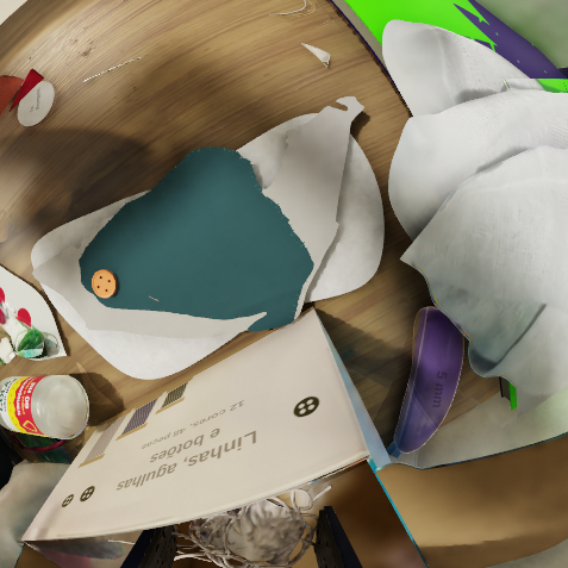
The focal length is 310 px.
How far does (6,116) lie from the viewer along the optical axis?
11.8 cm

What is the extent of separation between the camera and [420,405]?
15.1 cm

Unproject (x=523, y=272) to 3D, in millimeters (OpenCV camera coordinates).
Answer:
(96, -8, 98)

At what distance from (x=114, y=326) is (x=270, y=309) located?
7.8cm

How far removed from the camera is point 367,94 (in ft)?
0.44

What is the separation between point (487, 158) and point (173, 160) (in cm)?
13.8

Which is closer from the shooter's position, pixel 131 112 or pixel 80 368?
pixel 131 112

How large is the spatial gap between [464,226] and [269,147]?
8.9 cm

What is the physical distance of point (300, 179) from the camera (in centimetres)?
13.0

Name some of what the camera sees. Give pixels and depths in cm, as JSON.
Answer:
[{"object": "clear glue bottle", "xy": [26, 407], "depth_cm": 11.3}, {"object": "white sheet", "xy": [142, 293], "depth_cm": 13.1}]

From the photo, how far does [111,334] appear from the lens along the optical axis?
0.463ft

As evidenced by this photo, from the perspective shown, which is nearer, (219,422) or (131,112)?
(219,422)

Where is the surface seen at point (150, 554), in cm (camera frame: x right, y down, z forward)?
(-4.2, 8.8, 6.6)

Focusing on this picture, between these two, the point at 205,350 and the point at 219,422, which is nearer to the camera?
the point at 219,422

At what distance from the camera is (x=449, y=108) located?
10.2cm

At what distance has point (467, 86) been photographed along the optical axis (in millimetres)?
96

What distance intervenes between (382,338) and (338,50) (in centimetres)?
15.6

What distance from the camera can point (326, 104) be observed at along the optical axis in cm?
13.5
